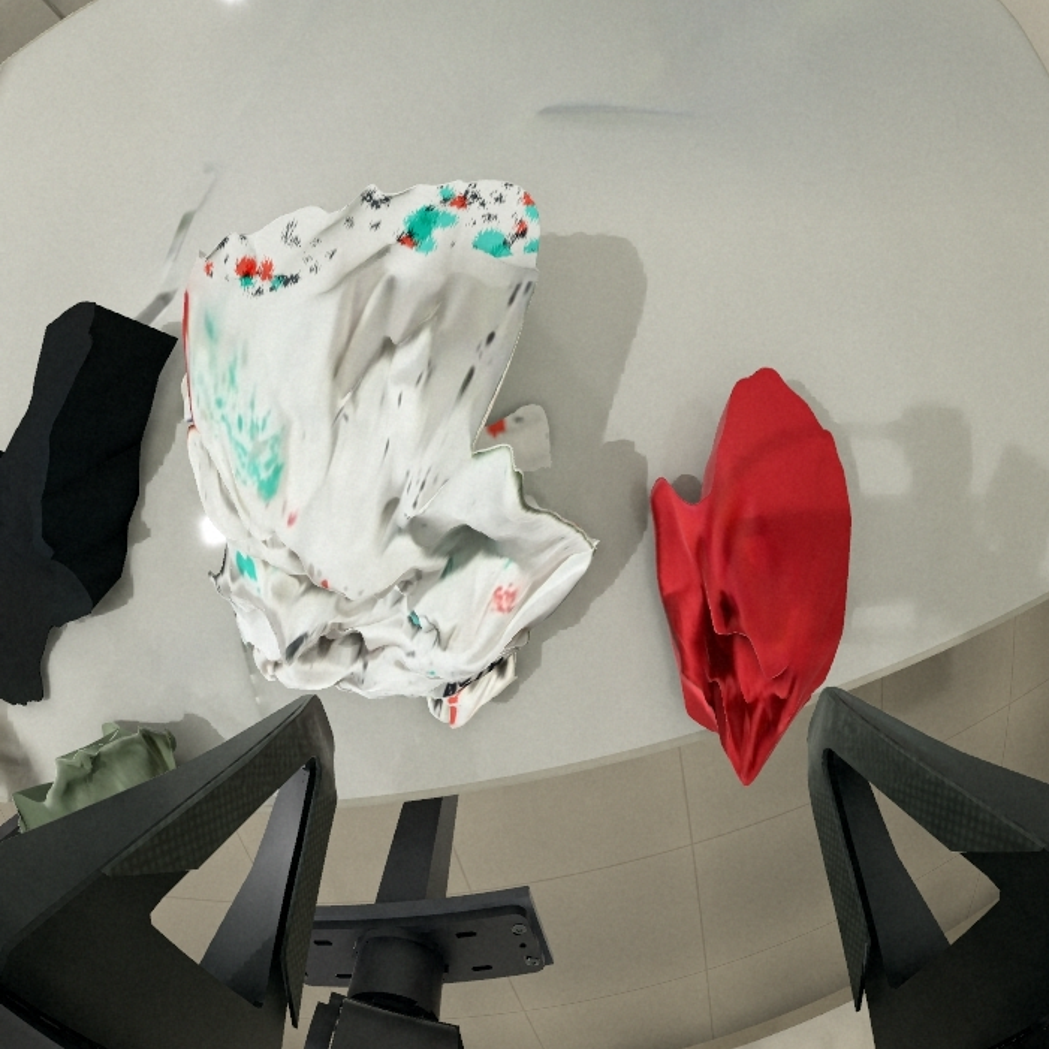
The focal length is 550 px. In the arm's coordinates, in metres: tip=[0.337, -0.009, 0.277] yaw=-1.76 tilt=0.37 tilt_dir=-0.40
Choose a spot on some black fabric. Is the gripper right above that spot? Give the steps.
Black fabric: at (95, 364)
Where the gripper would land: (529, 569)
Gap right in the image ~ -0.274 m
Gap up in the image ~ 0.125 m
Image right, in the arm's axes = (cos(yaw), sin(yaw)) = (cos(-1.76), sin(-1.76)) = (-0.188, -0.982)
Image up, in the arm's axes = (-sin(yaw), cos(yaw)) = (0.982, -0.188)
Move = gap right * image right + gap up * image up = -0.274 * (-0.188, -0.982) + 0.125 * (0.982, -0.188) = (0.174, 0.246) m
New position = tip + move = (0.337, -0.009) + (0.174, 0.246) = (0.511, 0.237) m
Distance to move = sqrt(0.174**2 + 0.246**2) = 0.301 m
Lined up (within 0.02 m)? 0.301 >= 0.02, so no
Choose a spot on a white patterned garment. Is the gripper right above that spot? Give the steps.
White patterned garment: at (377, 582)
Where the gripper would land: (529, 569)
Gap right in the image ~ -0.075 m
Gap up in the image ~ -0.002 m
Image right, in the arm's axes = (cos(yaw), sin(yaw)) = (cos(-1.76), sin(-1.76)) = (-0.188, -0.982)
Image up, in the arm's axes = (-sin(yaw), cos(yaw)) = (0.982, -0.188)
Move = gap right * image right + gap up * image up = -0.075 * (-0.188, -0.982) + (-0.002) * (0.982, -0.188) = (0.012, 0.074) m
New position = tip + move = (0.337, -0.009) + (0.012, 0.074) = (0.349, 0.065) m
Distance to move = sqrt(0.012**2 + 0.074**2) = 0.075 m
Lined up (within 0.02 m)? 0.075 >= 0.02, so no
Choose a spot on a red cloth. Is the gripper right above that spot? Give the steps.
Red cloth: at (735, 575)
Where the gripper would land: (529, 569)
Gap right in the image ~ 0.120 m
Gap up in the image ~ -0.009 m
Image right, in the arm's axes = (cos(yaw), sin(yaw)) = (cos(-1.76), sin(-1.76)) = (-0.188, -0.982)
Image up, in the arm's axes = (-sin(yaw), cos(yaw)) = (0.982, -0.188)
Move = gap right * image right + gap up * image up = 0.120 * (-0.188, -0.982) + (-0.009) * (0.982, -0.188) = (-0.031, -0.116) m
New position = tip + move = (0.337, -0.009) + (-0.031, -0.116) = (0.306, -0.125) m
Distance to move = sqrt((-0.031)**2 + (-0.116)**2) = 0.120 m
Lined up (within 0.02 m)? 0.120 >= 0.02, so no
